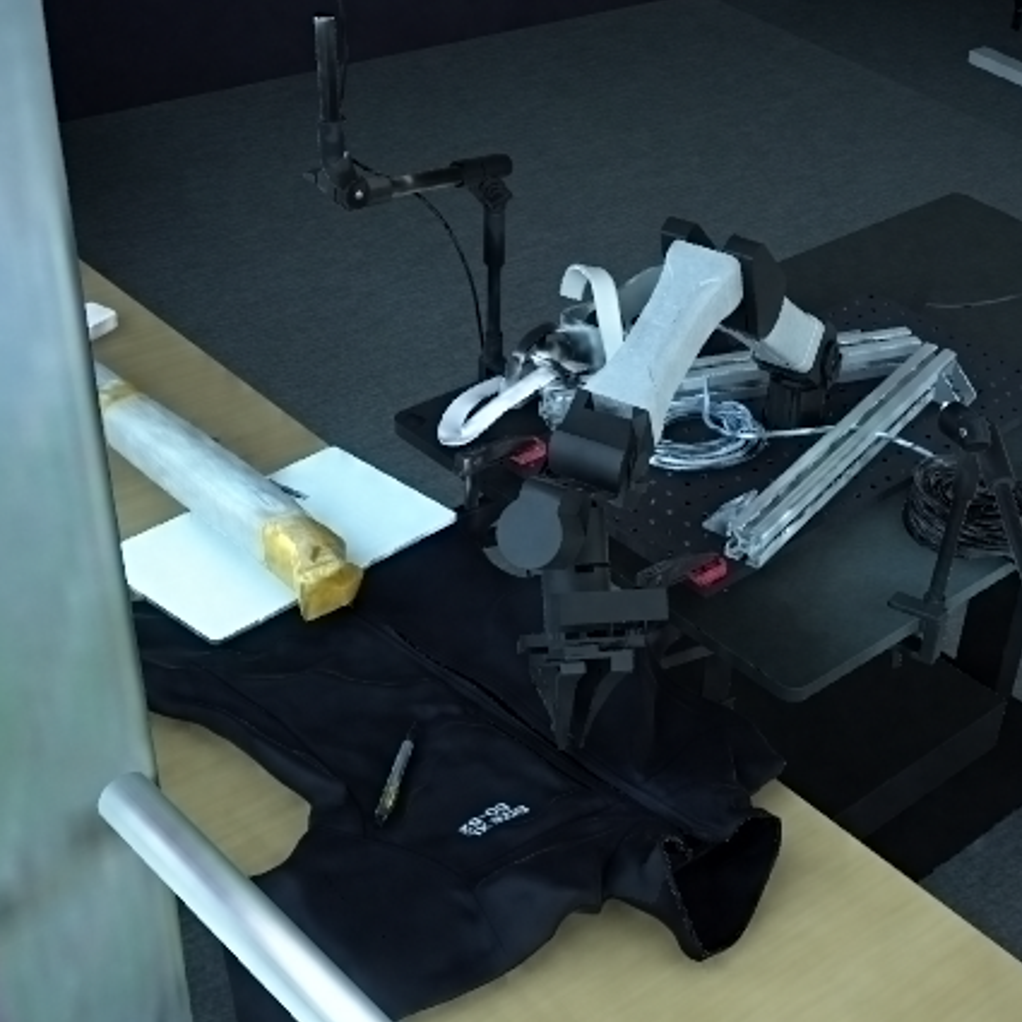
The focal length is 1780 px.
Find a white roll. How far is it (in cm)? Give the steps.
Pixel: (306, 571)
Edge pixels: (196, 514), (242, 461)
Size in pixels = sqrt((242 - 196)**2 + (514 - 461)**2) = 70 px
Real size ~ 6.9 cm
Depth = focal length * real size / size in pixels = 1780 * 6.9 / 70 = 175.5 cm
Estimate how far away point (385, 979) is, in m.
1.34
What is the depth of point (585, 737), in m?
1.54
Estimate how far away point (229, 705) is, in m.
1.55
